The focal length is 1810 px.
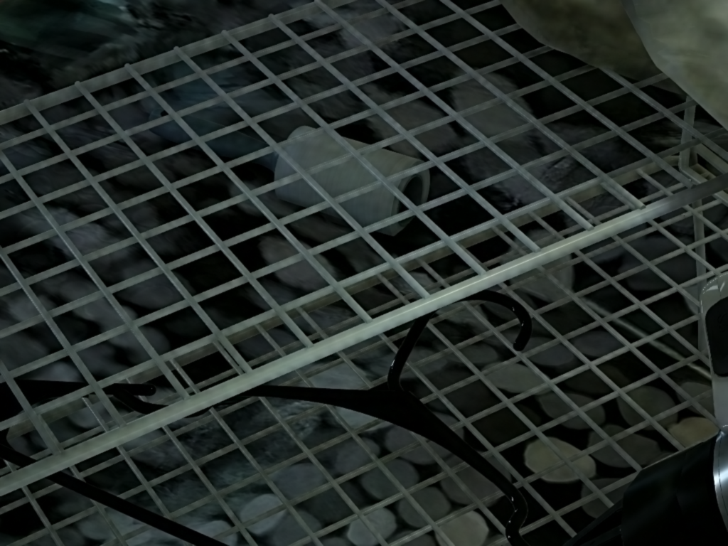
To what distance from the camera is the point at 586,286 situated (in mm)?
1321

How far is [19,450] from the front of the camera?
1.18m

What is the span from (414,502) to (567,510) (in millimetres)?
77

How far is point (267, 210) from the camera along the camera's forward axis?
0.79 m

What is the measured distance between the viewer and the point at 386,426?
3.720 feet

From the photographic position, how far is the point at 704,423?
3.850ft

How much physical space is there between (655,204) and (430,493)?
0.36 metres

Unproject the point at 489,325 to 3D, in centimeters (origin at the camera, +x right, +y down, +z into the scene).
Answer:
(7.0, 2.9, 101.9)

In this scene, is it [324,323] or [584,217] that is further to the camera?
[584,217]

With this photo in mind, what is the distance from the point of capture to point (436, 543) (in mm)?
1068

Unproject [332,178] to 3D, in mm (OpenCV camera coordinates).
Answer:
(-24, -71, 1358)

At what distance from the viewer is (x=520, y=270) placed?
29.46 inches

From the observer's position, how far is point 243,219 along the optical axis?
1368 mm

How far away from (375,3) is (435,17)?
0.06m

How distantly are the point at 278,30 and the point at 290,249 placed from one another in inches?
11.52

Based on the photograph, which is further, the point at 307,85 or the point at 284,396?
the point at 307,85

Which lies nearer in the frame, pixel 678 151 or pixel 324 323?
pixel 678 151
